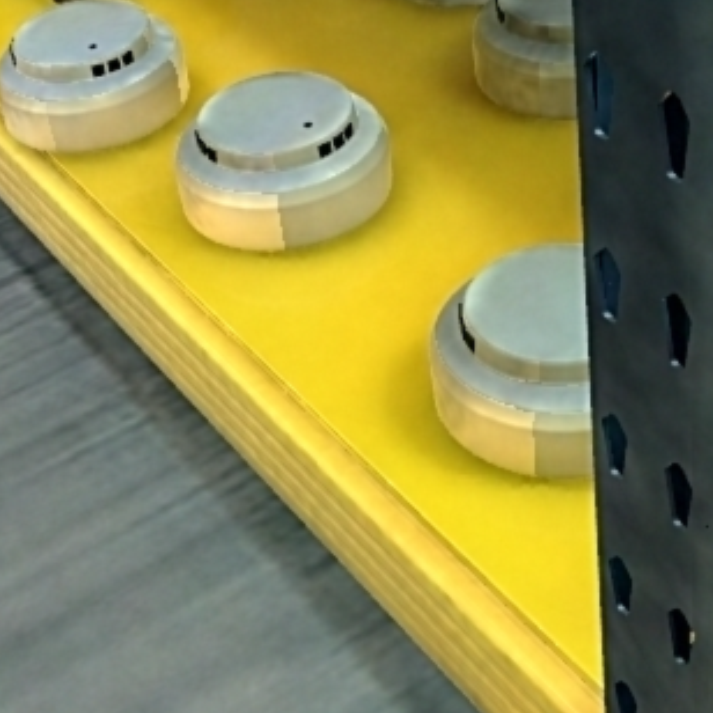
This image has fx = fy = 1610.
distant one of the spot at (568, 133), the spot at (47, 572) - the spot at (47, 572)
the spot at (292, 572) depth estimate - 85.8cm
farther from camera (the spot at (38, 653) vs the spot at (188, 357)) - the spot at (38, 653)
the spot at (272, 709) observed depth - 79.2cm
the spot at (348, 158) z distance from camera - 68.6cm
